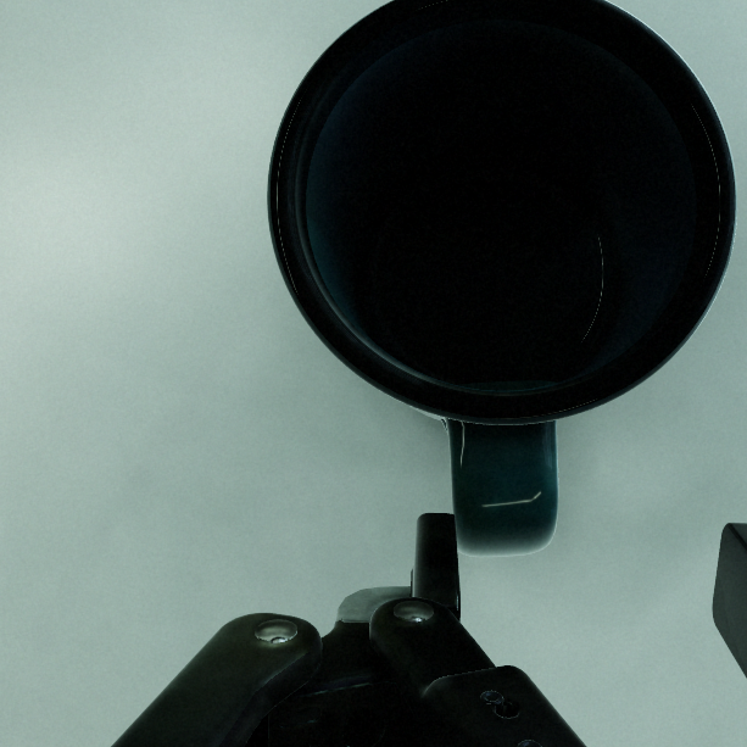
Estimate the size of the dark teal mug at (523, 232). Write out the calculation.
Actual span ≈ 10.3 cm
Endpoints: (375, 8), (628, 391)
Apparent span = √((628 - 375)² + (391 - 8)²) = 459 px
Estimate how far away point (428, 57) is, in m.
0.205
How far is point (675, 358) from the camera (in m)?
0.277
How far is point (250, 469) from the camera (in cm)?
27.0
